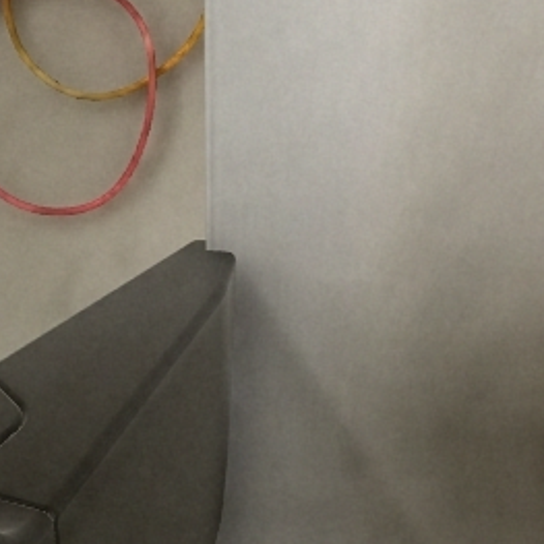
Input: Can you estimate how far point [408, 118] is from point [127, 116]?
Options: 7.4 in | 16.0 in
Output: 7.4 in
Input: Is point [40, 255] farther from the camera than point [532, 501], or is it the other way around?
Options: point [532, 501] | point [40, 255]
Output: point [40, 255]
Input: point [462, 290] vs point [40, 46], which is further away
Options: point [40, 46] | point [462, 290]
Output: point [40, 46]
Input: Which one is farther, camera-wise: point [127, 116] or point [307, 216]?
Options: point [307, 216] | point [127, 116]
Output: point [127, 116]
